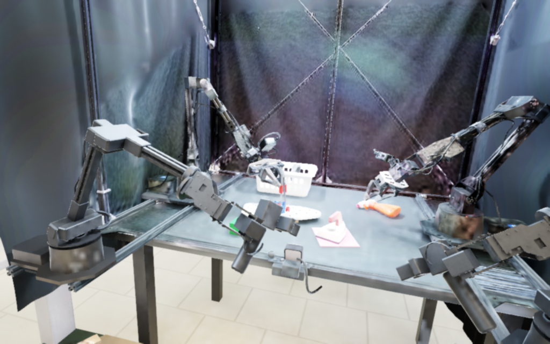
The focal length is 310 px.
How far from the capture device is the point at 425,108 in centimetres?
133.0

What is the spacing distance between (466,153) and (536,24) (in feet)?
1.736

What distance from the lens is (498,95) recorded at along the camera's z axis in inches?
43.26

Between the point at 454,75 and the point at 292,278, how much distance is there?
1.092 meters

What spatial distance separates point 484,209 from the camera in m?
1.205

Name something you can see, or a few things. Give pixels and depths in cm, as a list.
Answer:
- white toy ironing board (305, 213): 107.0 cm
- white basket (307, 184): 130.6 cm
- pink rectangular sheet (349, 243): 92.0 cm

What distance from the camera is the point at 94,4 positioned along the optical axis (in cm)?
85.5

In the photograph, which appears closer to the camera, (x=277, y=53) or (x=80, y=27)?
(x=80, y=27)

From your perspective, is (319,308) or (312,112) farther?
(319,308)

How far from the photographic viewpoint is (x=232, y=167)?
5.345 feet

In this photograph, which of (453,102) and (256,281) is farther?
(256,281)

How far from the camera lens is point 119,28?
0.927m

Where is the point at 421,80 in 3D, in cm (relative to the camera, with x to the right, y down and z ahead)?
(63.0, -39.1, 131.0)

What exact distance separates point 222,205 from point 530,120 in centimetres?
88.1

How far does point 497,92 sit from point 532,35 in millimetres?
217

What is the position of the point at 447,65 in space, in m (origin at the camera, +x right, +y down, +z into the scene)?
(0.718, -0.443, 1.274)

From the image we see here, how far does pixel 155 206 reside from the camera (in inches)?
45.08

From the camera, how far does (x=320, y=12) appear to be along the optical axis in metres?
1.349
